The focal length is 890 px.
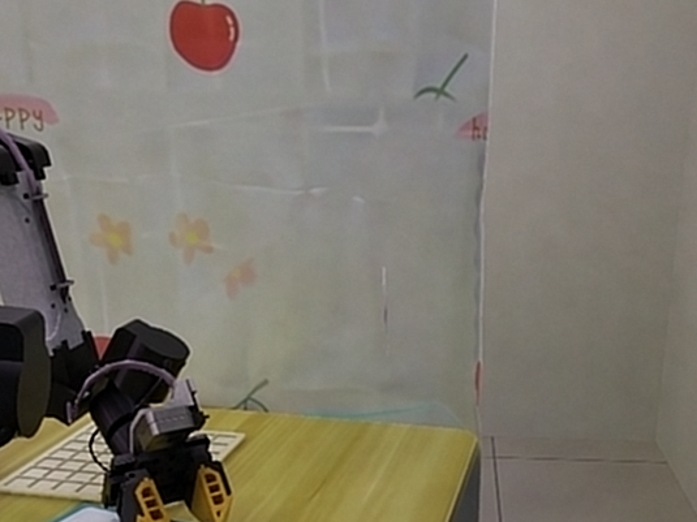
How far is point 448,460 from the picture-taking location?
3.678 ft

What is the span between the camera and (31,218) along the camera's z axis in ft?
3.027

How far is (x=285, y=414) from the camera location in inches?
51.03

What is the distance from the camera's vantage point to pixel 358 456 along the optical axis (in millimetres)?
1139

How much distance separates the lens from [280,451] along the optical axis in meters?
1.160
